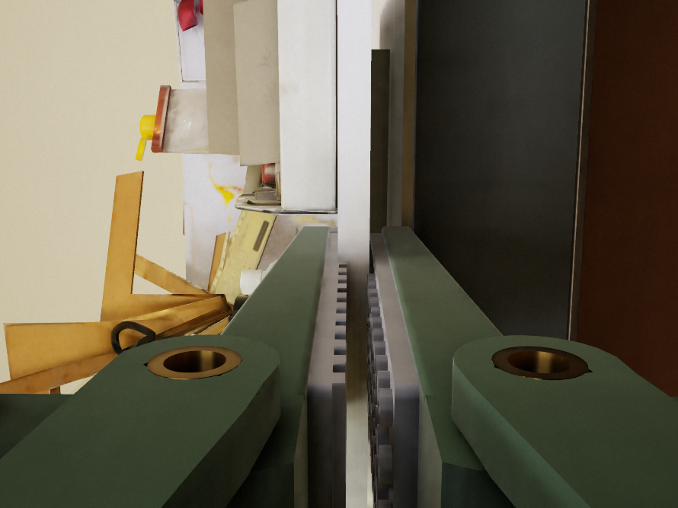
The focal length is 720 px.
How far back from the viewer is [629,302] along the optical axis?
0.659m

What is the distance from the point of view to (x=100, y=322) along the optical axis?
0.764 meters

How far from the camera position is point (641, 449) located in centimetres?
3.5

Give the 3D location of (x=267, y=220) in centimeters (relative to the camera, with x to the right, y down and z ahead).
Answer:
(-7.9, -3.7, 79.2)

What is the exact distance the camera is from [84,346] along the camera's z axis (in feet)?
2.504

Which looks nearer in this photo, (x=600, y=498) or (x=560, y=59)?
(x=600, y=498)

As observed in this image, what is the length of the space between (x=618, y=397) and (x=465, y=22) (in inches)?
3.84

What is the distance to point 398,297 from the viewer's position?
8.2cm

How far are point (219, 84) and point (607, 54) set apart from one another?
363 mm

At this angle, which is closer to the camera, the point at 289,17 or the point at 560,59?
the point at 560,59

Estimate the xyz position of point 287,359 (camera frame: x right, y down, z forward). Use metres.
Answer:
(-0.004, 0.009, 0.060)

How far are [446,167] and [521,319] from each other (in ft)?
0.105

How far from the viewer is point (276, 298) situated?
0.258 feet

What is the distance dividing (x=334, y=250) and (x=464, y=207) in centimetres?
3.5

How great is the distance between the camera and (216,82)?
0.716 meters

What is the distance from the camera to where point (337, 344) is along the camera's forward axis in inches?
2.63

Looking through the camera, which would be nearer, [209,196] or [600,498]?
[600,498]

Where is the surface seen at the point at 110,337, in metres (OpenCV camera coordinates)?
(-0.241, 0.087, 0.763)

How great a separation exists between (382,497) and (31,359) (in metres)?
0.778

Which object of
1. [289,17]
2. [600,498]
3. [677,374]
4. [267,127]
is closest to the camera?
[600,498]

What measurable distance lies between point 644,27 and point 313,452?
64.8 centimetres

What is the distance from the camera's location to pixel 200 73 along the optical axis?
79.5cm

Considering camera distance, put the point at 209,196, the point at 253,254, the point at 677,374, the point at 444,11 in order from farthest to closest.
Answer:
the point at 209,196, the point at 253,254, the point at 677,374, the point at 444,11
